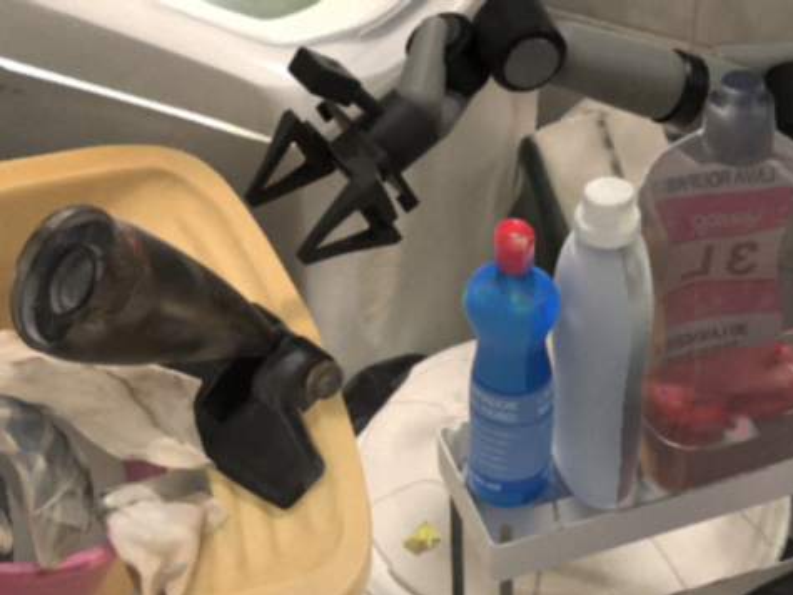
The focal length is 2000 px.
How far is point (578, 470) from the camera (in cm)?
147.1
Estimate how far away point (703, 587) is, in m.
1.74
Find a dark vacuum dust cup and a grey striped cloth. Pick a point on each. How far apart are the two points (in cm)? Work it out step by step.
Dark vacuum dust cup: pixel (257, 433), depth: about 158.5 cm
Grey striped cloth: pixel (49, 453), depth: about 149.4 cm
Offset across the image: about 14.3 cm
Depth offset = 158.5 - 149.4 = 9.1 cm
Distance = sqrt(offset across the image^2 + depth offset^2) = sqrt(14.3^2 + 9.1^2) = 16.9 cm
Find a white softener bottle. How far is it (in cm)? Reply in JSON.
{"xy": [590, 321], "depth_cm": 137.1}
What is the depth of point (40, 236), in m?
1.50
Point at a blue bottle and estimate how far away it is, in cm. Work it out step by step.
Location: (520, 401)
Opposite edges: (469, 385), (553, 385)
Size in the image = 553 - 469 = 84 px
True size: about 6.0 cm
Depth = focal length * true size / size in the image = 2000 * 6.0 / 84 = 142.9 cm
